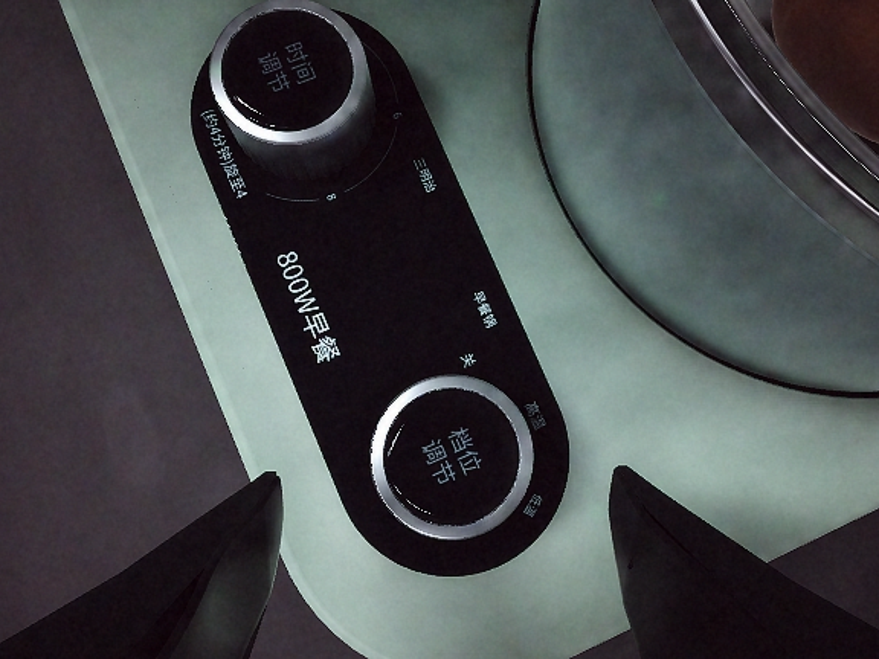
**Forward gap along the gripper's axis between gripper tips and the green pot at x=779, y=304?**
5 mm

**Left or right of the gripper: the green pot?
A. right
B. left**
A

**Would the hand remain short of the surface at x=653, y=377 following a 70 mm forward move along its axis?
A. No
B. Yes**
A

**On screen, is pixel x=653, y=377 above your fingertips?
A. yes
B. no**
A

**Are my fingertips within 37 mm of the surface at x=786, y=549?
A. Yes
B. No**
B

